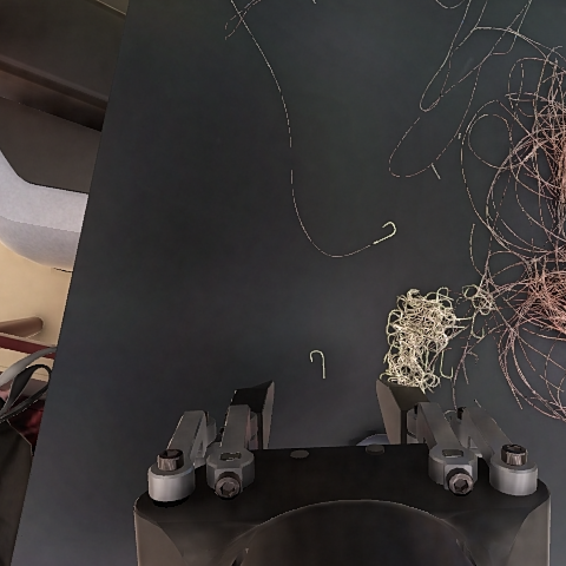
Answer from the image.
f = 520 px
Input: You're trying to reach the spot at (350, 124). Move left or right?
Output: right
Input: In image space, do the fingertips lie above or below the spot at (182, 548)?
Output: above
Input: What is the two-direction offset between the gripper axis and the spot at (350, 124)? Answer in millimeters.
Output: right: 17, up: 128
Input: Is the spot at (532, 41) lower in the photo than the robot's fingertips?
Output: no
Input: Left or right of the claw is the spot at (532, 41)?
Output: right
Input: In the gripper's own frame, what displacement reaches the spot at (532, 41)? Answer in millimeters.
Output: right: 122, up: 177, forward: 82
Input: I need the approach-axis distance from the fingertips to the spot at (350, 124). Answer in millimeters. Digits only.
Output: 72
